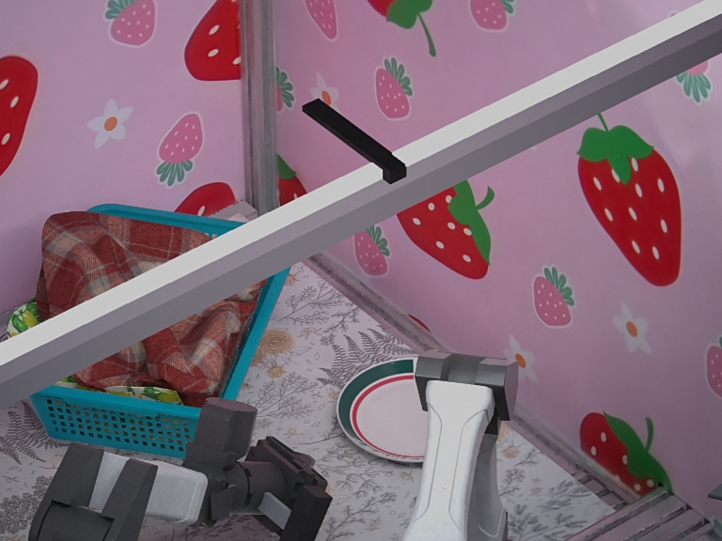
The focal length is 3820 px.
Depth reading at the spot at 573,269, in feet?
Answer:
14.0 ft
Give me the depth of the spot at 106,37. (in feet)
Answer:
14.7 ft
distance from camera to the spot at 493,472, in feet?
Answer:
12.9 ft
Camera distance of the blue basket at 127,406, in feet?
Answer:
14.0 ft
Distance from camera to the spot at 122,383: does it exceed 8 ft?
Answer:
Yes
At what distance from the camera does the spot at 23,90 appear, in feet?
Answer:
14.6 ft
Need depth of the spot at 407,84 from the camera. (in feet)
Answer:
14.4 ft
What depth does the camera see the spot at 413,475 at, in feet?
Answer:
14.2 ft
